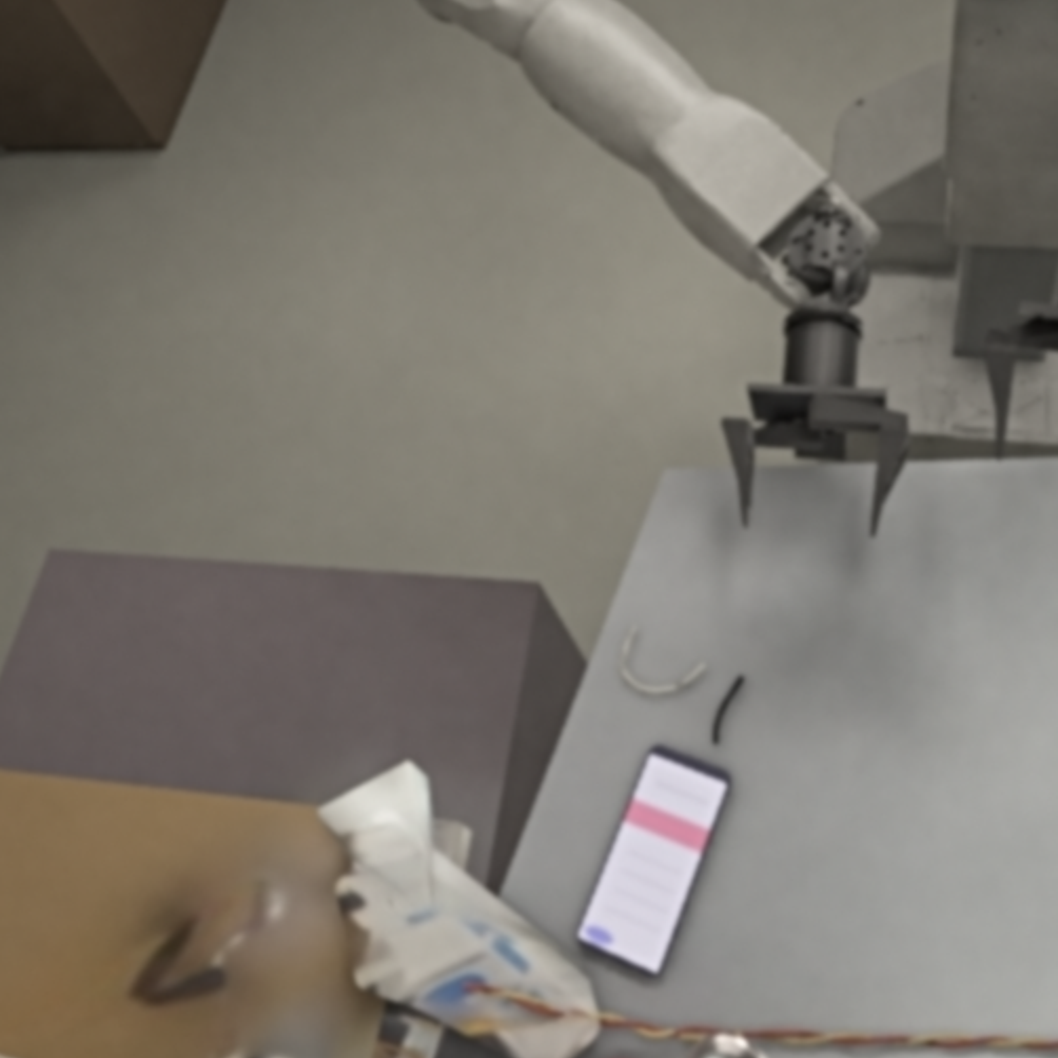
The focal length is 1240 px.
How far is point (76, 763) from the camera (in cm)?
134.4
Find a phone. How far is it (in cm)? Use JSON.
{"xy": [629, 890], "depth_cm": 93.2}
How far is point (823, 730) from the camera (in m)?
0.976
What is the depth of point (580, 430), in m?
2.031
